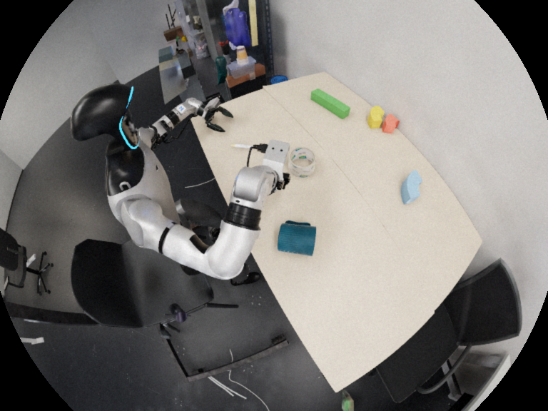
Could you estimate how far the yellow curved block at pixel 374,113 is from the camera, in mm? 717
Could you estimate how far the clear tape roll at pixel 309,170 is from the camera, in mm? 617
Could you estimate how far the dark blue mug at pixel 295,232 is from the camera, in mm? 490
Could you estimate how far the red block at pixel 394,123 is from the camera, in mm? 691
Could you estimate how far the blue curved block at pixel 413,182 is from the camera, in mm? 563
